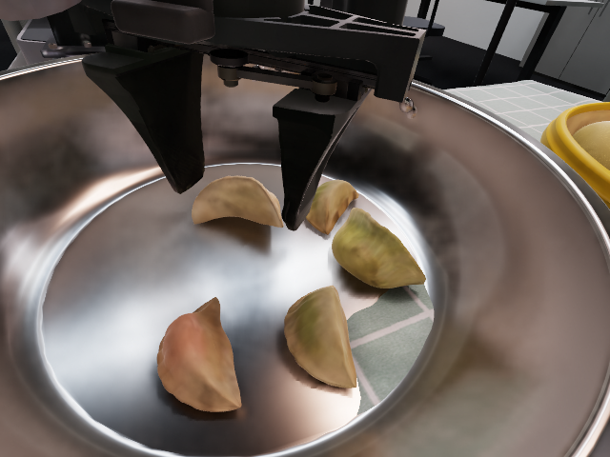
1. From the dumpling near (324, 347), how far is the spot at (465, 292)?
Approx. 0.079 meters
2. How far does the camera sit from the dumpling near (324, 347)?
Approx. 0.126 meters
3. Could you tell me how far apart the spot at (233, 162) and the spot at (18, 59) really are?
Approx. 0.566 meters
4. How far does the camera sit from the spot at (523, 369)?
Approx. 0.104 meters
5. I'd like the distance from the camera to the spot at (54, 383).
Approx. 0.122 meters
